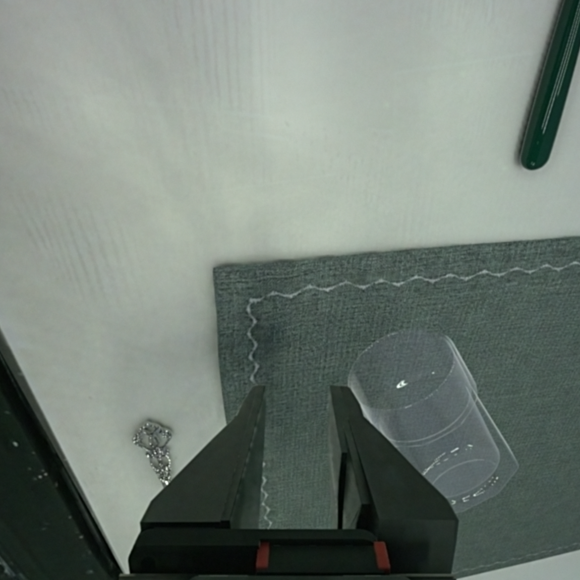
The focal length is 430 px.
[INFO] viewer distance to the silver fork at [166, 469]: 321 millimetres.
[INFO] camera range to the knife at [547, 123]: 213 millimetres.
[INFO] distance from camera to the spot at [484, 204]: 248 millimetres.
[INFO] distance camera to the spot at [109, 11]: 170 millimetres.
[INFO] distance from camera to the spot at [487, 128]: 223 millimetres.
